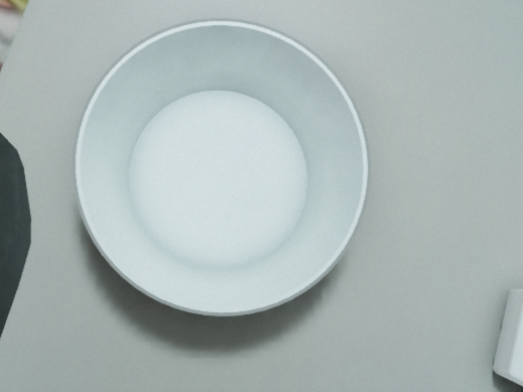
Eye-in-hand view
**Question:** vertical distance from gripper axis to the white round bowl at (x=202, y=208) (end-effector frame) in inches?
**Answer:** down by 7.6 inches

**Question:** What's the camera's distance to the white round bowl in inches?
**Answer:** approx. 16.8 inches

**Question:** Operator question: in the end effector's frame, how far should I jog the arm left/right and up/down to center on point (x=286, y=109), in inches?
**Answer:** right by 0.1 inches, down by 6.1 inches

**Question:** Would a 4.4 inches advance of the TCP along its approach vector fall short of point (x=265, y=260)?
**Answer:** yes

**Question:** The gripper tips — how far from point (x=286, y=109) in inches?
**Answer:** approx. 13.5 inches

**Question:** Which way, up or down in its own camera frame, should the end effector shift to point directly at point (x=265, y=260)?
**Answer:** down

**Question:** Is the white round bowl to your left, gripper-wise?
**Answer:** yes

